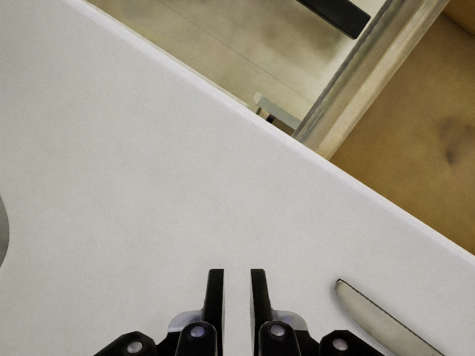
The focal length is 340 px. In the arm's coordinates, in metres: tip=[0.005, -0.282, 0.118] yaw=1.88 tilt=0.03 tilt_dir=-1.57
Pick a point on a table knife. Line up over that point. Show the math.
Table knife: pixel (365, 316)
Going straight down, the gripper lands at: (239, 245)
Error right in the picture ≈ 0.075 m
Error up in the picture ≈ -0.043 m
Picture right, in the arm's axes = (cos(yaw), sin(yaw)) = (cos(1.88), sin(1.88)) = (-0.304, 0.953)
Picture up, in the arm's axes = (-sin(yaw), cos(yaw)) = (-0.953, -0.304)
Move = error right × picture right + error up × picture up = 0.075 × (-0.304, 0.953) + (-0.043) × (-0.953, -0.304) = (0.018, 0.085) m
New position = tip + move = (0.005, -0.282) + (0.018, 0.085) = (0.023, -0.197) m
Distance to move = √(0.018² + 0.085²) = 0.087 m
Lined up before the move (within 0.02 m)? 0.087 ≥ 0.02, so no
